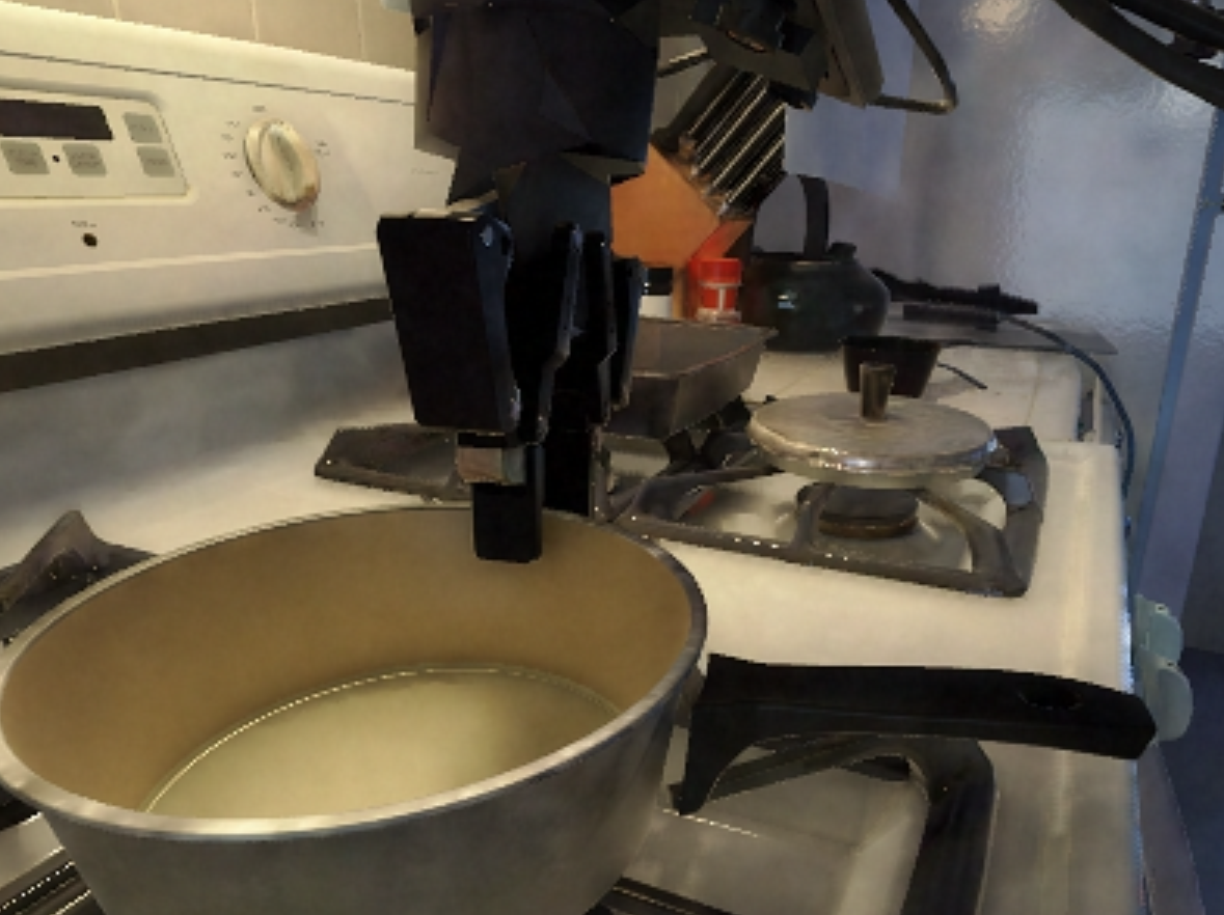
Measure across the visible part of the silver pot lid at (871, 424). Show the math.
Physical span ≈ 15.5 cm
Edge pixels: (748, 424), (990, 424)
Span in the image = 990 − 748 = 242 px
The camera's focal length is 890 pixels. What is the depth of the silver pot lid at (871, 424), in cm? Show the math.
Depth = focal length × physical span / span in the image = 890 × 15.5 / 242 = 57.0 cm
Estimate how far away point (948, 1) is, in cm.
130.2
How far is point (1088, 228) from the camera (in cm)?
132.7
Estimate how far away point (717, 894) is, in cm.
29.3
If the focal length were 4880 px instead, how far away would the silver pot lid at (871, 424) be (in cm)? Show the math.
Depth = focal length × physical span / span in the image = 4880 × 15.5 / 242 = 312.6 cm
